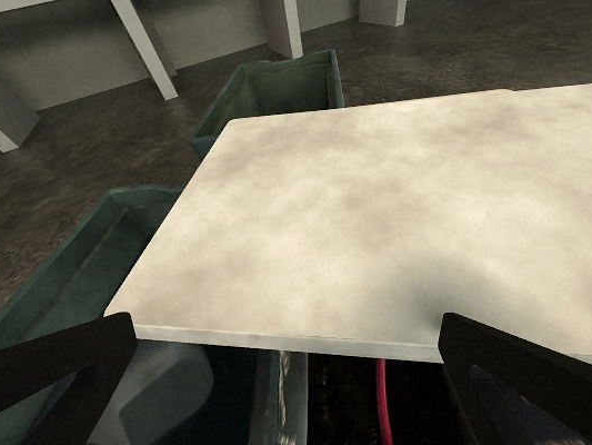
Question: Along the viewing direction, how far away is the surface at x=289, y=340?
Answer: about 17.0 centimetres

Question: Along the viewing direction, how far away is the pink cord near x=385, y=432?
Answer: about 50.4 centimetres

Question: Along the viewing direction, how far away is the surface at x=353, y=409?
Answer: about 55.6 centimetres

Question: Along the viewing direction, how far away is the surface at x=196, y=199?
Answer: about 28.4 centimetres

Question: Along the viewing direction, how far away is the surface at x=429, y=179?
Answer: about 24.0 centimetres

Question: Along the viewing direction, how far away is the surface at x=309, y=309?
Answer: about 17.4 centimetres

